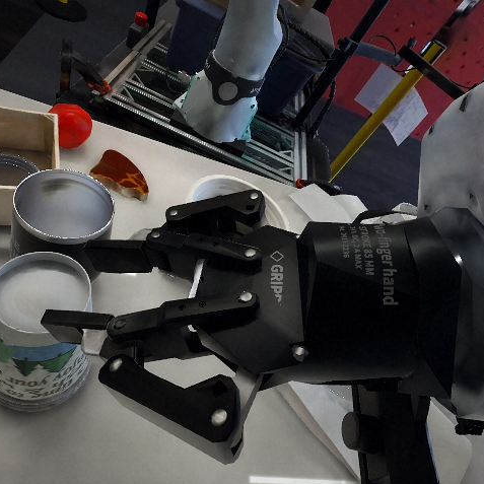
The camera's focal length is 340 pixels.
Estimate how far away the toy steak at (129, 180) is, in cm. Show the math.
True size: about 8.3 cm
Edges: (99, 160), (148, 194)
Size in the image = sqrt((148 - 99)^2 + (194 - 160)^2) = 60 px
Distance = focal length * true size / size in the image = 340 * 8.3 / 60 = 47.0 cm
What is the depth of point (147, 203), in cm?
48.5
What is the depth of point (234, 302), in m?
0.145
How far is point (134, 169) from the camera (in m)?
0.497
